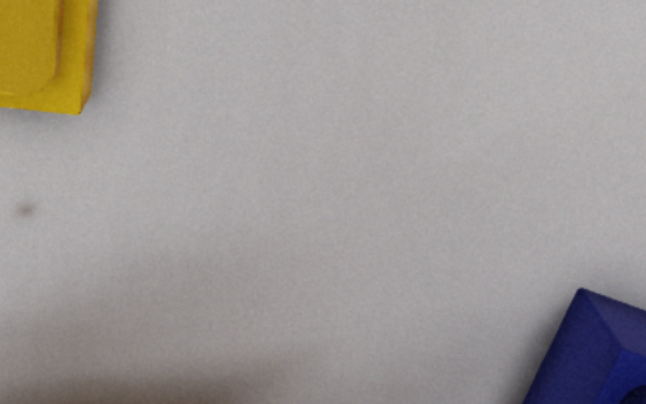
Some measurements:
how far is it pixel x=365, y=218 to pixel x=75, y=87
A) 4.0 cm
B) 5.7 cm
A) 4.0 cm
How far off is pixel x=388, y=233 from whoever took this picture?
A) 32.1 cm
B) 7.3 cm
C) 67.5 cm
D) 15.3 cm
D) 15.3 cm
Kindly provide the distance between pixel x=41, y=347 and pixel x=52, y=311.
0.5 cm
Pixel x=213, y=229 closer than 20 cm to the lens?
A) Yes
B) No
A) Yes
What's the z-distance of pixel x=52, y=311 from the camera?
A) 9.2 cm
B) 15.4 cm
B) 15.4 cm
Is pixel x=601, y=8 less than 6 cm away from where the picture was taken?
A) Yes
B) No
B) No
